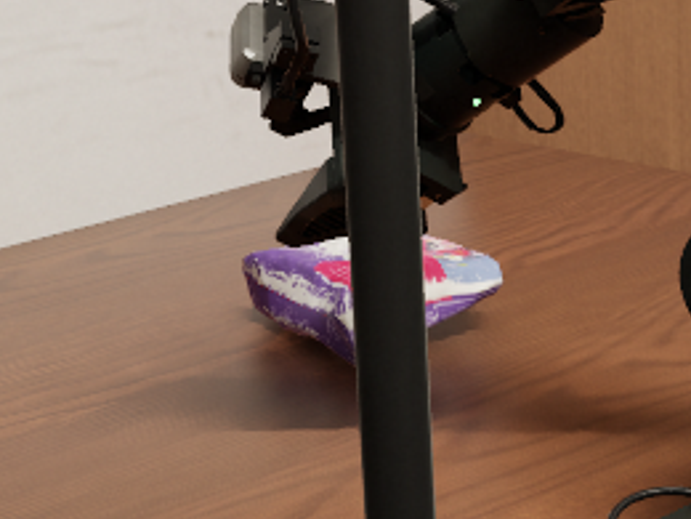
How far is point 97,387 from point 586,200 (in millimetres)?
536

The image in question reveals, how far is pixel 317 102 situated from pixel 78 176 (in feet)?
0.873

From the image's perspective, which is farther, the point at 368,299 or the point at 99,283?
the point at 99,283

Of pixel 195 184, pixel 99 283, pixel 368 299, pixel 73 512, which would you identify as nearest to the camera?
pixel 368 299

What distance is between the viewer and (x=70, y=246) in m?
1.492

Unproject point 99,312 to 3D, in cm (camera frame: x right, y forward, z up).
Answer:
(-17.1, 131.7, -3.7)

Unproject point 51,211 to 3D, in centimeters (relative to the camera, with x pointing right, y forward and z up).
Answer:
(-23.7, 152.1, 3.8)

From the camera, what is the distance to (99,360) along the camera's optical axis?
1.216 m

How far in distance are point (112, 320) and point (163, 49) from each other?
354mm

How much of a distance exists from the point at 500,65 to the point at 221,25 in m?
0.723

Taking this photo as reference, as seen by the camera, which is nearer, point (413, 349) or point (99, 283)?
point (413, 349)

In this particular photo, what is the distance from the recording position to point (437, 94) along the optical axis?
942 millimetres

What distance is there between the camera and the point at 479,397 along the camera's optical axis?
3.677 ft

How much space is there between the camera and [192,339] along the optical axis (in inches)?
49.21

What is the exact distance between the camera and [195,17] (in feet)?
5.232

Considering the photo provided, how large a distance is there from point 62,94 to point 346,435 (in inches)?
21.55

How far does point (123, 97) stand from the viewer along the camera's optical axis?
5.101ft

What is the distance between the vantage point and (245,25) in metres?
0.943

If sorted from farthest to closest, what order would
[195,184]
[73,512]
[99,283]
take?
1. [195,184]
2. [99,283]
3. [73,512]

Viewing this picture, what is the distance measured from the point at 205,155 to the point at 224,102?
1.93 inches

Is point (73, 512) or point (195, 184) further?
point (195, 184)

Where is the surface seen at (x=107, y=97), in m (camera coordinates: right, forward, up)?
(-0.194, 1.544, 0.133)

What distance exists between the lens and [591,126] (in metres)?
1.702
